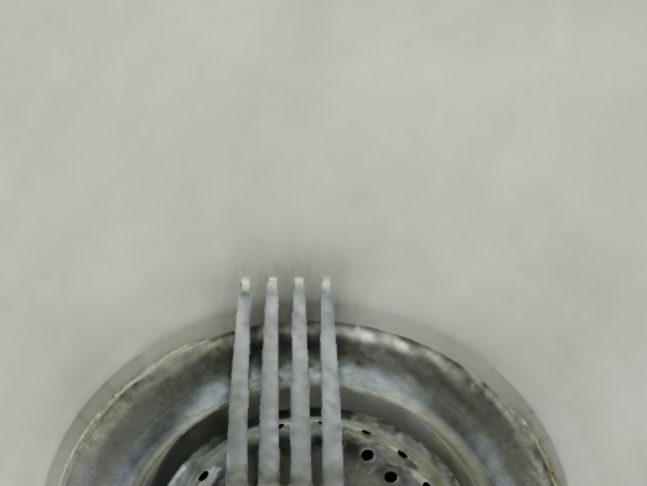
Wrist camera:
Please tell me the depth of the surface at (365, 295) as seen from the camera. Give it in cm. About 13.0 cm
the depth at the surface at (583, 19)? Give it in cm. About 13.2 cm
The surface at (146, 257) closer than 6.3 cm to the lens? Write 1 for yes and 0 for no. 0
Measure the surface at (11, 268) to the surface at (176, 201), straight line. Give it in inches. About 1.5 in
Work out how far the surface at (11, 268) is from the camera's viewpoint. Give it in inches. About 5.0 in
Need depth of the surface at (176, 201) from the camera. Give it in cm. About 12.8 cm
